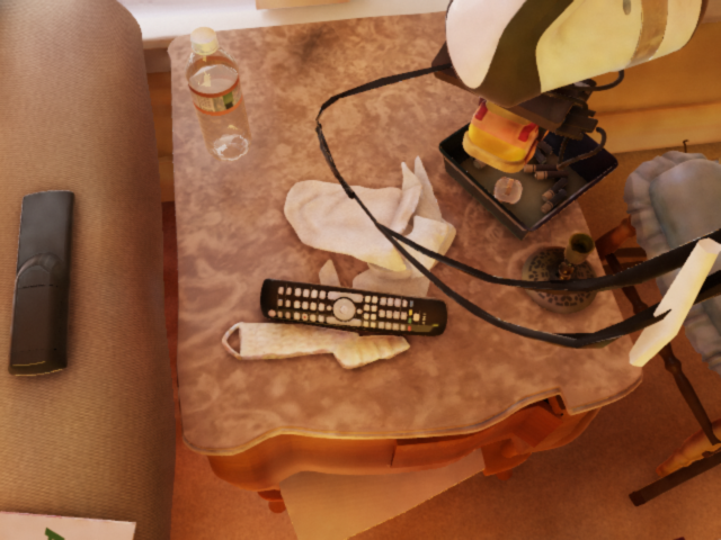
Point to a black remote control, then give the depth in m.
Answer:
(303,307), 0.752 m

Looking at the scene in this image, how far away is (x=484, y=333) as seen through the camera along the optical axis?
30.61 inches

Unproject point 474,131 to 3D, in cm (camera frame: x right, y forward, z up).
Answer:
(12.8, 72.9, 15.5)

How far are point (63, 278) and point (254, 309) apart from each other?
226 millimetres

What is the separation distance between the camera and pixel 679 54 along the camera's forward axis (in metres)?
1.378

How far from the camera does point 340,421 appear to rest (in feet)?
2.373

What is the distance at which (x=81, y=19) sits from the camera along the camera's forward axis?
84.2 cm

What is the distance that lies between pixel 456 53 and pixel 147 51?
0.856m

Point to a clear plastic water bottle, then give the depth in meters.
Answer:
(219, 74), 0.757 meters

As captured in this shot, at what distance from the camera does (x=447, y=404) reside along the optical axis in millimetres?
735

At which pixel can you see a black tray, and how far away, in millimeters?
[508,216], 813 millimeters

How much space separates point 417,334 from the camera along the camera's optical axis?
737mm

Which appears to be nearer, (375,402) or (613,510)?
(375,402)

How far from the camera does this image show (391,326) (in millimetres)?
739

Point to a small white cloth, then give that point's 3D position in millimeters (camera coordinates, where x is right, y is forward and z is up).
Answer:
(305, 341), at (-64, 760, -83)

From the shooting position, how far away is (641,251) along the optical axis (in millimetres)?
1275

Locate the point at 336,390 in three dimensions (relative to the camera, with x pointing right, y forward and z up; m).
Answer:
(-0.027, 0.740, -0.137)

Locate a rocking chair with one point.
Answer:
(700, 449)

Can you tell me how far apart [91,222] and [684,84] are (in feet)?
4.362

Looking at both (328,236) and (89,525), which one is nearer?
(89,525)

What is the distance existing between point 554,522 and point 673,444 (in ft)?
0.968

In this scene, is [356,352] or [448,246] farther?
[448,246]
